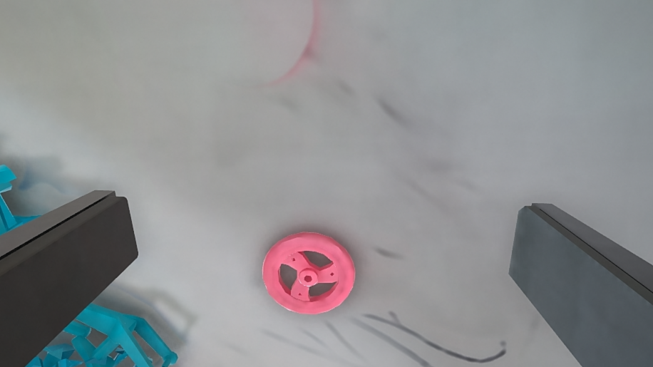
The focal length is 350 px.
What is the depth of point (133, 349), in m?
0.12
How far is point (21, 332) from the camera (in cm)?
4.8
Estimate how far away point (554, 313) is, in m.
0.06
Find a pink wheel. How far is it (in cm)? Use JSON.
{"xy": [297, 303], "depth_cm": 12.0}
